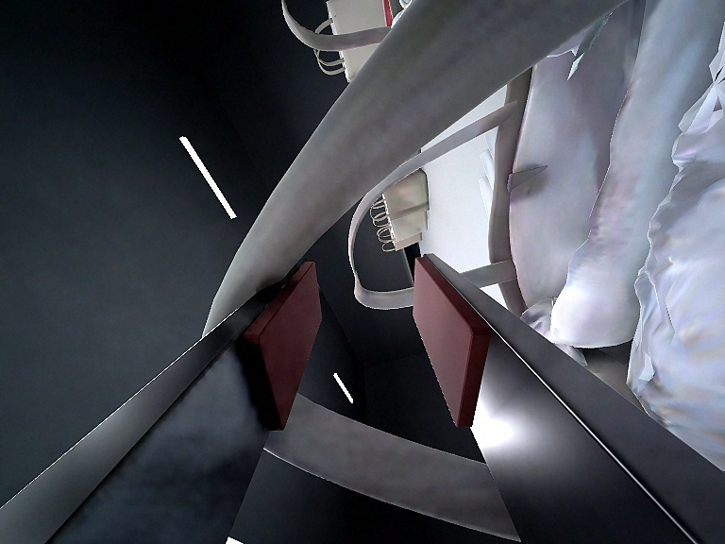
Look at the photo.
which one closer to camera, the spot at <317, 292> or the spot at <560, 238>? That would be the spot at <317, 292>.
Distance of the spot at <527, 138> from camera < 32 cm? yes
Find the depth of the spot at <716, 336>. The camera is 7.2 cm from the spot at <716, 336>.
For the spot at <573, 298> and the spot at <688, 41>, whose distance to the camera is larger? Farther: the spot at <573, 298>
